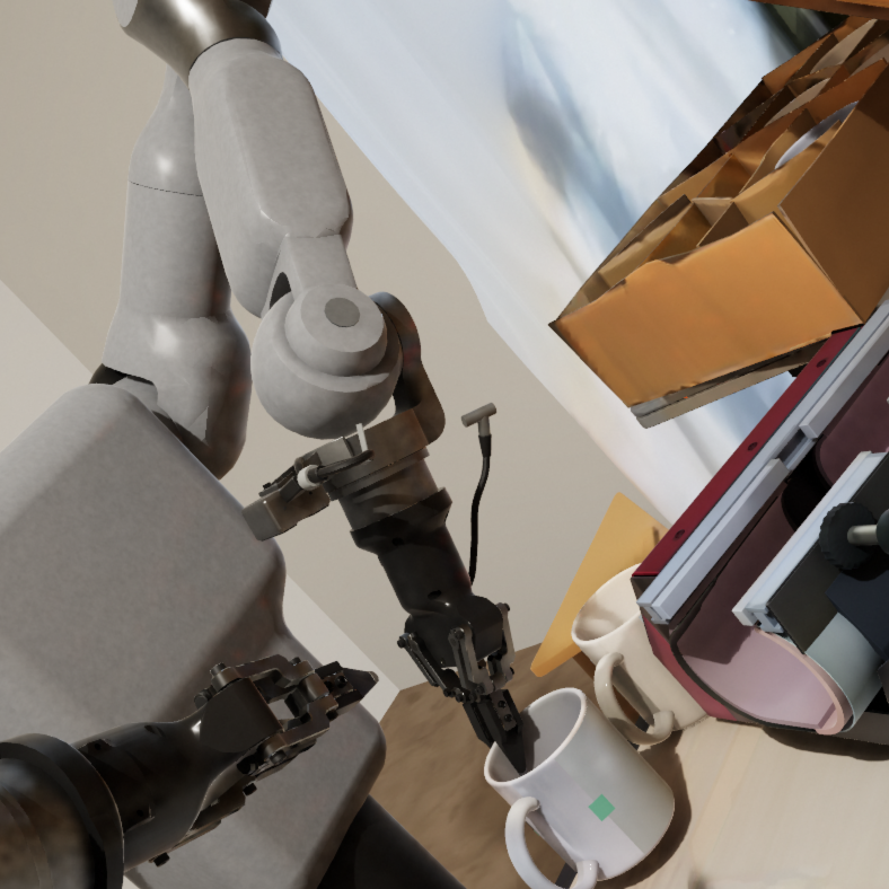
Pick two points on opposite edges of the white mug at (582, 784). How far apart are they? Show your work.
Actual span ≈ 10.8 cm
Endpoints: (508, 852), (629, 742)
Span in the image = sqrt((629 - 508)^2 + (852 - 742)^2) = 164 px
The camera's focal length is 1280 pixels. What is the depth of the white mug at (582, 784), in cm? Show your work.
Depth = focal length * actual span / span in the image = 1280 * 10.8 / 164 = 84.3 cm
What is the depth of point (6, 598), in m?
0.827
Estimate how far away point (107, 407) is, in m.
0.937
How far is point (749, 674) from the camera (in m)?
0.804
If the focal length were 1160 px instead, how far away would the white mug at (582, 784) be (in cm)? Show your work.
Depth = focal length * actual span / span in the image = 1160 * 10.8 / 164 = 76.4 cm
